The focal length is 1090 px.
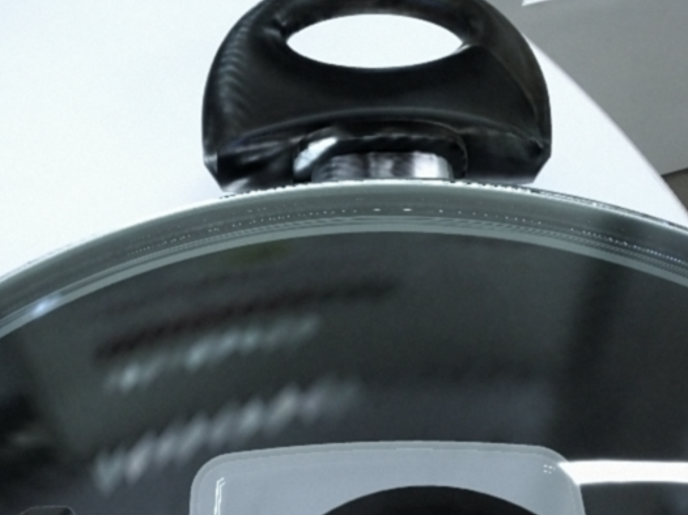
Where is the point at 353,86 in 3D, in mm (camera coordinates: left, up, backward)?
(-2, 39, -253)

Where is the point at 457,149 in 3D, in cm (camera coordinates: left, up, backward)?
(-2.6, 2.5, -25.0)

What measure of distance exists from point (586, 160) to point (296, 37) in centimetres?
12.7

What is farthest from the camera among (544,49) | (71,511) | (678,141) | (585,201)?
(678,141)

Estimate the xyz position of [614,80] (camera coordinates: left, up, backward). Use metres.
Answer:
(-0.298, 0.196, -1.228)

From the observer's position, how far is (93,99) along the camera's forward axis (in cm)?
41.5

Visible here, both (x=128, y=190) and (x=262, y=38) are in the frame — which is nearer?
(x=262, y=38)

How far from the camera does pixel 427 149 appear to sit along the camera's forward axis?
25.0 centimetres

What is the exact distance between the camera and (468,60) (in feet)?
0.847

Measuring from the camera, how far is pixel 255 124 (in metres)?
0.251

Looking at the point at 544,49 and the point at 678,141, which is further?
the point at 678,141

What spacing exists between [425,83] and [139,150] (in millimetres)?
171

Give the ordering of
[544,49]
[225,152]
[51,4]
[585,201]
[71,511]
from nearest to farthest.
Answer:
1. [71,511]
2. [585,201]
3. [225,152]
4. [51,4]
5. [544,49]

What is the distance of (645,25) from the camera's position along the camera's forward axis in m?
1.181

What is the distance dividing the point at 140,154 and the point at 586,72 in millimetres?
890

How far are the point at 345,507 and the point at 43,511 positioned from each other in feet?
0.129

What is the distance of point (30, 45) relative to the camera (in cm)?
43.7

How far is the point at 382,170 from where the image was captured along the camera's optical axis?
0.245 meters

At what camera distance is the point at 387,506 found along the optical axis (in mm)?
126

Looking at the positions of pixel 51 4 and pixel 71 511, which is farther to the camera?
pixel 51 4

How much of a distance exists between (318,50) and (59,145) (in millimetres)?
109

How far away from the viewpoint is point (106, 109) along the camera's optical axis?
1.350 feet

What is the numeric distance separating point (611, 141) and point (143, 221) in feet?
0.744
